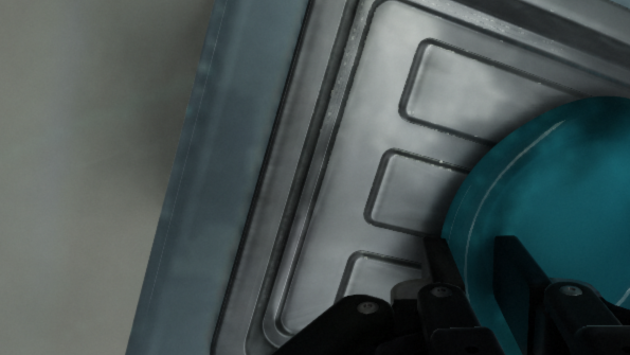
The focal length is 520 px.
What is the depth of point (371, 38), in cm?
15.4
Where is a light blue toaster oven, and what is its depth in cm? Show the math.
Location: (214, 111)
Opposite edges: (171, 166), (255, 187)
Apparent size = sqrt((255 - 171)^2 + (187 - 166)^2) = 87 px
Real size ≈ 2.4 cm
Distance = focal length * real size / apparent size = 520 * 2.4 / 87 = 14.3 cm
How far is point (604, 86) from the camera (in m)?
0.18
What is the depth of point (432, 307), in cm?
11.6
